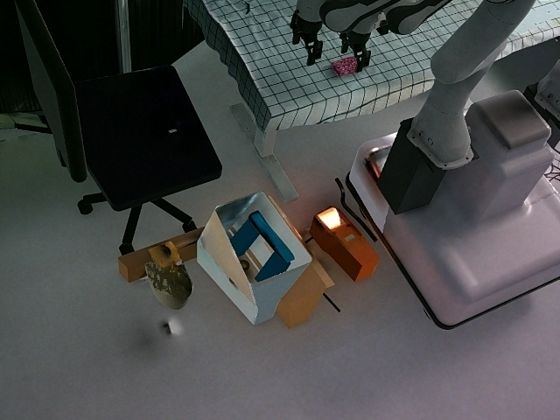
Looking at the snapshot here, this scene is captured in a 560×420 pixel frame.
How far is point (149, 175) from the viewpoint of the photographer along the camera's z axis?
236.2cm

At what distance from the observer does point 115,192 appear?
2.31 meters

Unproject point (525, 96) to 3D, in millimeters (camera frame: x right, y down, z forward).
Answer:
(838, -387, 2493)

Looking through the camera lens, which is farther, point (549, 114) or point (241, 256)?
point (241, 256)

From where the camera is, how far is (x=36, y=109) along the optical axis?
3.01m

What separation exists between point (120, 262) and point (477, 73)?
1372 mm

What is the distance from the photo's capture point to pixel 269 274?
2555mm

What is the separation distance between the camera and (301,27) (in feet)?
6.63

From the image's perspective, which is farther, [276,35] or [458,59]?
[276,35]

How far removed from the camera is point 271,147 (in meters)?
3.00

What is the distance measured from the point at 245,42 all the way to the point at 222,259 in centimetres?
73.2

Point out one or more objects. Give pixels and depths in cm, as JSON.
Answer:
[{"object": "white tub", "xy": [214, 241], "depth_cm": 253.7}, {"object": "office chair", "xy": [171, 143], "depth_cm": 244.4}]

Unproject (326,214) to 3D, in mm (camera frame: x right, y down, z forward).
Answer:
(179, 18, 2790)

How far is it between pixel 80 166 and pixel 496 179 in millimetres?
1283

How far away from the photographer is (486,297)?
8.022 feet

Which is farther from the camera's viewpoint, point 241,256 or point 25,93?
point 25,93

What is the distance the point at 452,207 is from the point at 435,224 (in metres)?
0.10

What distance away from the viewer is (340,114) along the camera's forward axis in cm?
235.6
